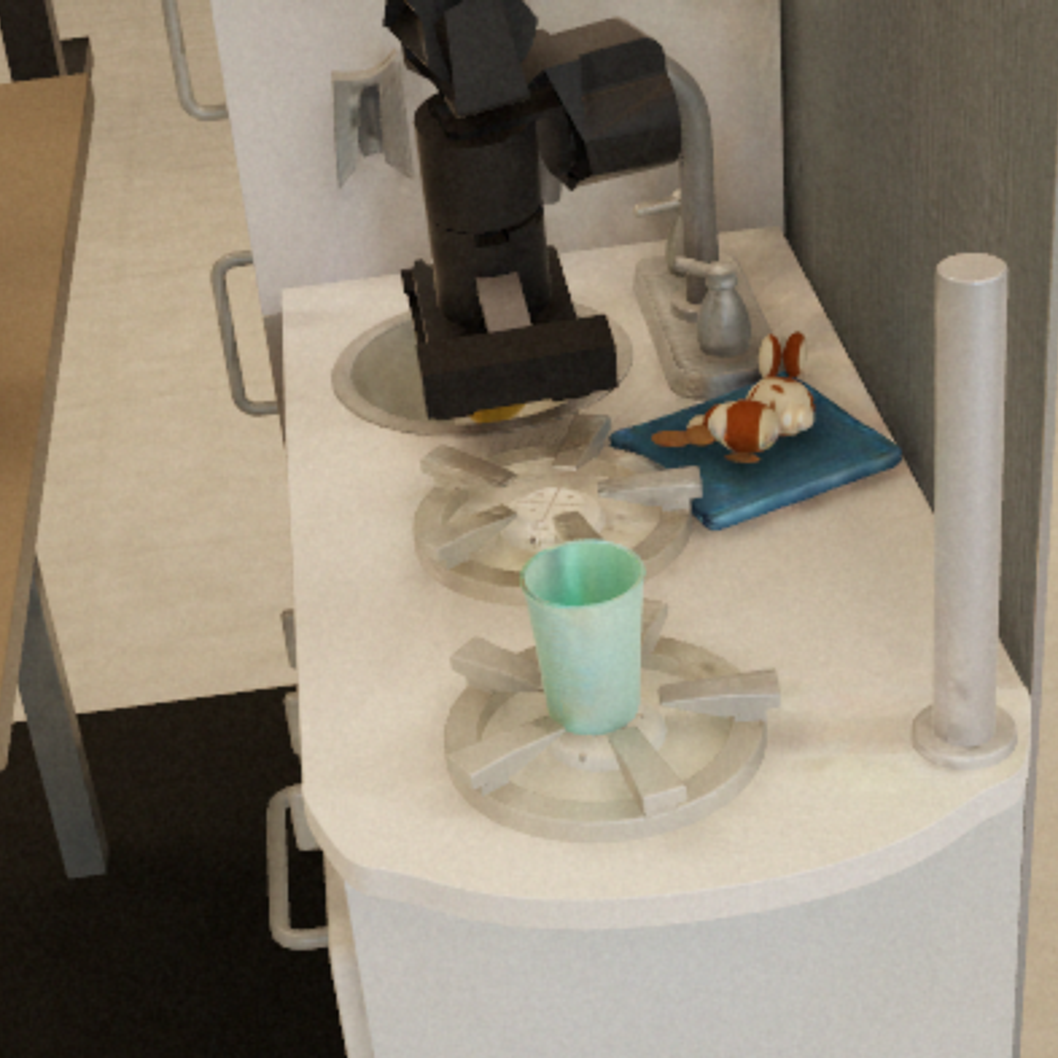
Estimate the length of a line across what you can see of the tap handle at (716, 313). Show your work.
Physical size ≈ 5.0 cm
Opposite edges: (704, 264), (727, 357)
Apparent size = √((727 - 704)² + (357 - 264)²) = 96 px
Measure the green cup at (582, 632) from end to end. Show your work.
Physical size ≈ 7.7 cm
Opposite edges: (582, 541), (582, 734)
Apparent size = 734 - 541 = 193 px
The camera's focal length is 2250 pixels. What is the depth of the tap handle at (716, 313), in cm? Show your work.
Depth = focal length × physical size / apparent size = 2250 × 5.0 / 96 = 117.2 cm
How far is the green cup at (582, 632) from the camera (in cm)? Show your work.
Depth = focal length × physical size / apparent size = 2250 × 7.7 / 193 = 89.8 cm
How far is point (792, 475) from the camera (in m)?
1.066
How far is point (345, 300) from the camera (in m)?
1.290
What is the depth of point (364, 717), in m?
0.948
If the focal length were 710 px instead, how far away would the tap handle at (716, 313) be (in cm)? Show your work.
Depth = focal length × physical size / apparent size = 710 × 5.0 / 96 = 37.0 cm
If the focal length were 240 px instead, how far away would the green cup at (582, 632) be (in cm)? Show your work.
Depth = focal length × physical size / apparent size = 240 × 7.7 / 193 = 9.6 cm
